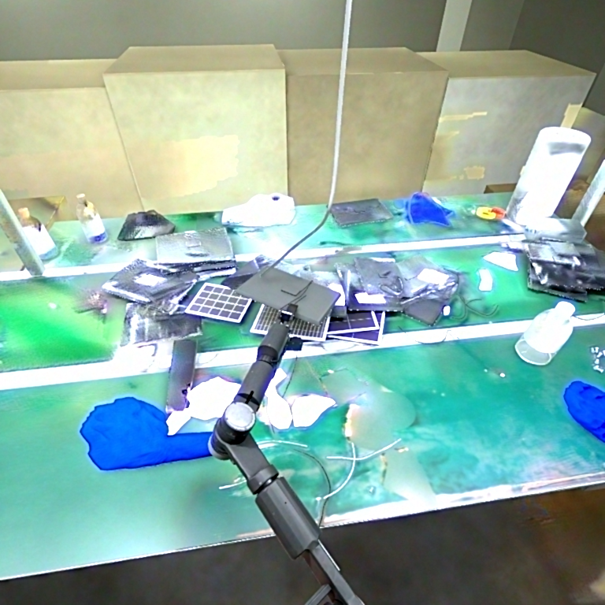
Input: How much farther than the grey panel seen at column 272, row 295 is point column 518, row 188 from the camera in mm?
Output: 512mm
Input: Which one is closer up, the translucent bottle seen at column 532, row 343 or the blue cloth seen at column 423, row 203?
Output: the translucent bottle
Input: Give me the depth of point column 3, row 509. Measure in mm.
Output: 721mm
